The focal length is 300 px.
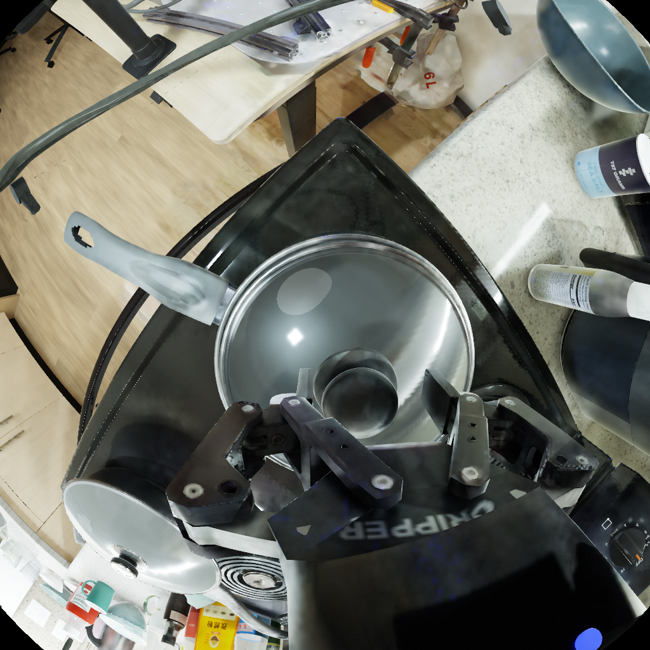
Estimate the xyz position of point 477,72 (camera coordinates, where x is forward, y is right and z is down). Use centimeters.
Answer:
(73.1, 58.5, -96.9)

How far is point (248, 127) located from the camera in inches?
41.10

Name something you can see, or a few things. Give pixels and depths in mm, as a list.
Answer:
- salt canister (622, 169): 218 mm
- cooking pot (156, 274): 184 mm

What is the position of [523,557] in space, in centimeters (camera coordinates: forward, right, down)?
(2.6, 2.8, 3.3)

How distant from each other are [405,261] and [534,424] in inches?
5.07

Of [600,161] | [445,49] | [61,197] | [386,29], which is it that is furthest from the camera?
[61,197]

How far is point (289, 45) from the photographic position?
286mm

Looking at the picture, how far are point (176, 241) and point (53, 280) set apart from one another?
86.2 cm

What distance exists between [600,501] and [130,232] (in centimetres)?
169.5

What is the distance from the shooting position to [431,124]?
105.8 centimetres

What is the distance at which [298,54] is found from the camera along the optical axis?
309 millimetres

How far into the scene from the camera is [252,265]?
11.21 inches

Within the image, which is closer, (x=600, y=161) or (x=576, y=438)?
(x=600, y=161)

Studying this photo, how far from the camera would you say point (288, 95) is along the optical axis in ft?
1.243

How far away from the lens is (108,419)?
0.310 metres

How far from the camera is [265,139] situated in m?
1.061

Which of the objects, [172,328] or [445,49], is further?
[445,49]

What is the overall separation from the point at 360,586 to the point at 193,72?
55.9 centimetres
